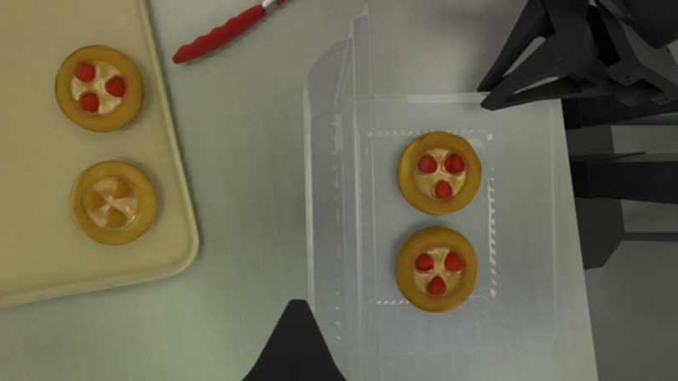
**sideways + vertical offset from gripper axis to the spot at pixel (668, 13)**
0.189 metres right and 0.074 metres up

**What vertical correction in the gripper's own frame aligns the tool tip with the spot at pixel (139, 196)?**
0.069 metres down

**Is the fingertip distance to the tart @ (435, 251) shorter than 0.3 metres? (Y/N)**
Y

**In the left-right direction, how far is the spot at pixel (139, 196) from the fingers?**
0.138 metres left

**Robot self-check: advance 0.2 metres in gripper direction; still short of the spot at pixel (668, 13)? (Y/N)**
N

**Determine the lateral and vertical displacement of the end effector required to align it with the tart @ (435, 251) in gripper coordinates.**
0.116 metres right and 0.116 metres down

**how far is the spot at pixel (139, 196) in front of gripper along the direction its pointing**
Roughly 0.204 metres

